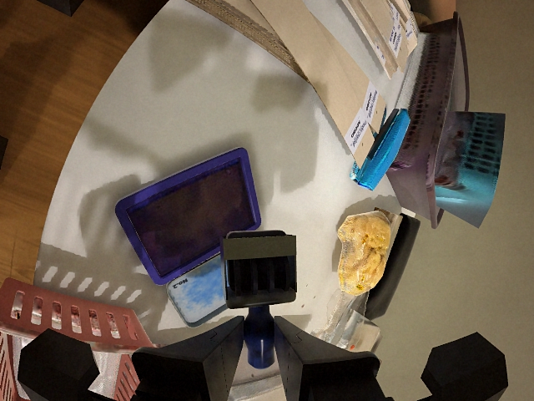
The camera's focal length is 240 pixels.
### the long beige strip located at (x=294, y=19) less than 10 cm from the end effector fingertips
no

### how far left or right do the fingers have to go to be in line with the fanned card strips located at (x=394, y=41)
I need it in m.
0.166 m to the right

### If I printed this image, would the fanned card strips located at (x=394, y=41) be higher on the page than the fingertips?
yes

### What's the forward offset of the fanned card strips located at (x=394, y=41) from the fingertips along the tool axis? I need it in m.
roughly 0.130 m

